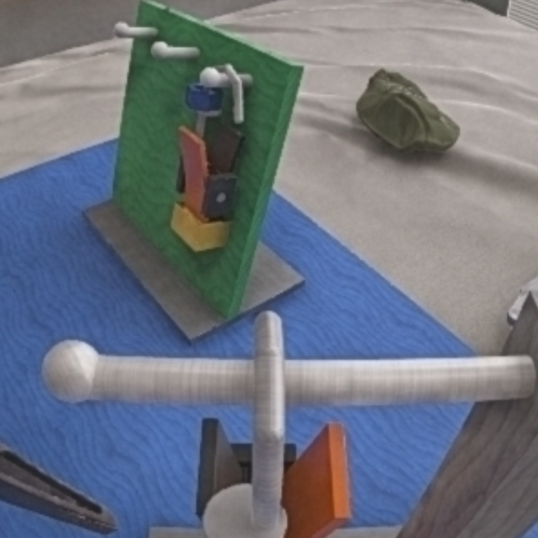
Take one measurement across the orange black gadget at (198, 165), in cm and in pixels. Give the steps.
Real size ≈ 3.4 cm
Edge pixels: (179, 165), (234, 167)
Apparent size = √((234 - 179)² + (167 - 165)²) = 55 px
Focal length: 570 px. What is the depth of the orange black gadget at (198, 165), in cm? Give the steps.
Distance from the camera = focal length × real size / apparent size = 570 × 3.4 / 55 = 35.2 cm
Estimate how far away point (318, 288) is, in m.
0.42
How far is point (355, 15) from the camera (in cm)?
98.0
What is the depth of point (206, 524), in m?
0.10
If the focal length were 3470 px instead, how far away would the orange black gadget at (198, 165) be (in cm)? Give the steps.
Distance from the camera = focal length × real size / apparent size = 3470 × 3.4 / 55 = 214.5 cm
